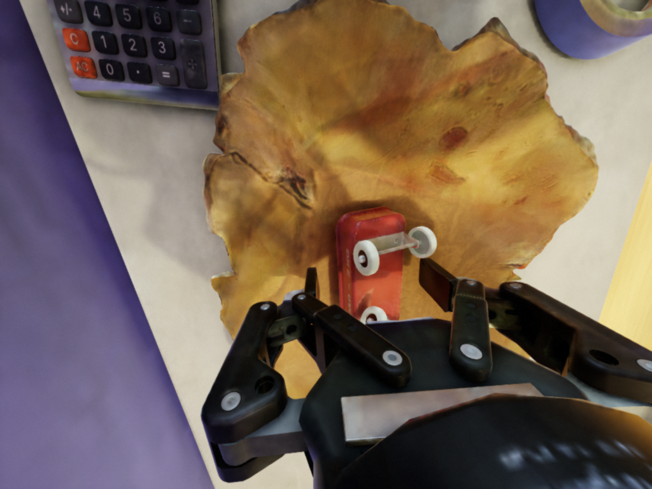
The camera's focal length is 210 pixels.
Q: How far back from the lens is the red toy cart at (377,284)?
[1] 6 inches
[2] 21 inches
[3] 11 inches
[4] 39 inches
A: 1
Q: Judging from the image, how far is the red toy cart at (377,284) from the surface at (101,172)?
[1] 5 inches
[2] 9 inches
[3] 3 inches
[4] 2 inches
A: 2
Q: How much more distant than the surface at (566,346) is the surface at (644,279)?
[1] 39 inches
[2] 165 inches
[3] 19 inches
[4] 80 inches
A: 1
